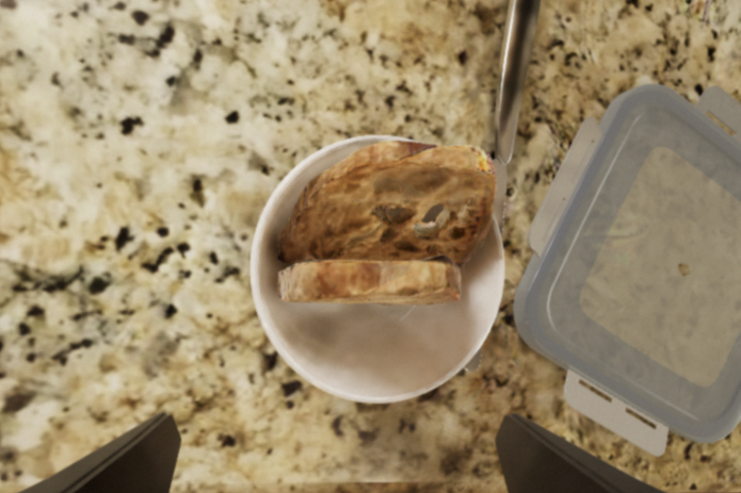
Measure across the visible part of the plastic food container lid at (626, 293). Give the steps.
Physical size ≈ 19.6 cm
Endpoints: (626, 91), (626, 439)
Size in pixels = 439 − 91 = 348 px
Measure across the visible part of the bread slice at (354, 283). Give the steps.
Physical size ≈ 6.8 cm
Endpoints: (277, 287), (460, 278)
Size in pixels = √((460 − 277)² + (287 − 278)²) = 183 px
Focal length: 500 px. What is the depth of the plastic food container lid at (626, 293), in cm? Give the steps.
Distance from the camera = focal length × physical size / size in pixels = 500 × 19.6 / 348 = 28.2 cm
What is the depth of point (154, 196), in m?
0.231
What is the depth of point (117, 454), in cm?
8.5
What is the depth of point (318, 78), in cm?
24.6
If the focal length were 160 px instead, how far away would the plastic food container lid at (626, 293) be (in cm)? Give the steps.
Distance from the camera = focal length × physical size / size in pixels = 160 × 19.6 / 348 = 9.0 cm
